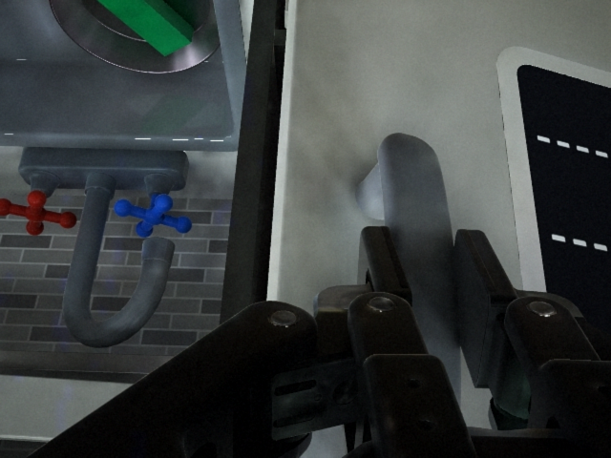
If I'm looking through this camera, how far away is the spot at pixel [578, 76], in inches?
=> It's 10.4 in away.
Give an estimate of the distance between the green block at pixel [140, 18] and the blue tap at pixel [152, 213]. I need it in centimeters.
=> Straight line: 14.5 cm.
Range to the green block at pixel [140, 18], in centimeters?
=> The green block at pixel [140, 18] sits about 50.5 cm away.
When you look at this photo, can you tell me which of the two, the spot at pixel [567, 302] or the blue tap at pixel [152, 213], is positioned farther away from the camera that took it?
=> The blue tap at pixel [152, 213], it's more distant.
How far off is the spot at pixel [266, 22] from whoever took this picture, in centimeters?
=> It's about 34.8 cm away.
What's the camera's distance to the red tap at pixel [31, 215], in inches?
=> It's roughly 21.3 in from the lens.
